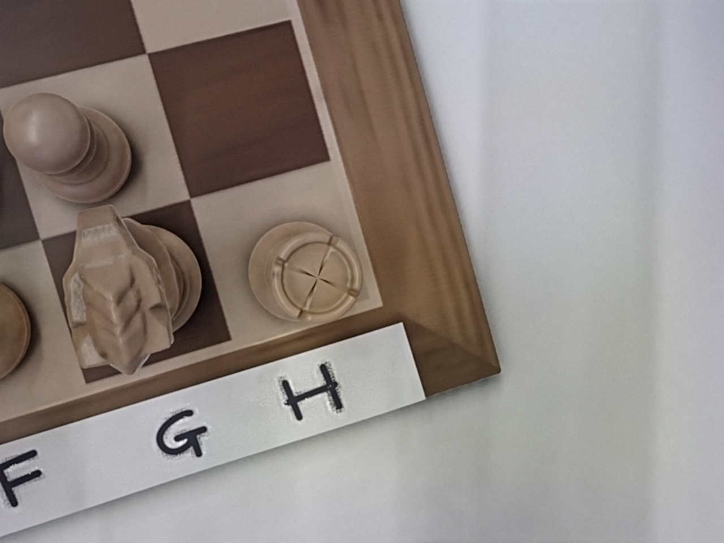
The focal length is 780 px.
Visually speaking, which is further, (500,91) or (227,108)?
(500,91)

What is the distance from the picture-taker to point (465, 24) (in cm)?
23.5

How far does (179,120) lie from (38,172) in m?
0.039

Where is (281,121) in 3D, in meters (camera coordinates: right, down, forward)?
(-0.022, -0.041, 0.214)

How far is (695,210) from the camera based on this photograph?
0.817ft

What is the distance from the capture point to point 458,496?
0.238 meters

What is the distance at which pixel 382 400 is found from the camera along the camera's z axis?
0.717 feet

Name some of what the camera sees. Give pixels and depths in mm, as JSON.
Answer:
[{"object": "paper strip", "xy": [328, 374], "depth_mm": 216}, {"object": "light tan rook", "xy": [286, 273], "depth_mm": 163}, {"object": "light tan knight", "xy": [124, 261], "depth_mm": 140}, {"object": "beige pawn", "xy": [66, 142], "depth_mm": 157}]

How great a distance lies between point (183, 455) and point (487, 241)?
108mm

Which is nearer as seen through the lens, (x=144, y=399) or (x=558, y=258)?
(x=144, y=399)

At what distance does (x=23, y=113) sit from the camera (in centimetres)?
15.4

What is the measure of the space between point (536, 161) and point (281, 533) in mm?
135

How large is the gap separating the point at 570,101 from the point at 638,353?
8.2 cm

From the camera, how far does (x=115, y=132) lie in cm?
19.4

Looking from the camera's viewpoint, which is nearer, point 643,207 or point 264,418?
point 264,418

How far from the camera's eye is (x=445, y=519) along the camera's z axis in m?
0.238

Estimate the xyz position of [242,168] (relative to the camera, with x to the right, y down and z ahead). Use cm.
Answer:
(-3.2, -2.8, 21.3)

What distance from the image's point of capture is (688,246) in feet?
0.817
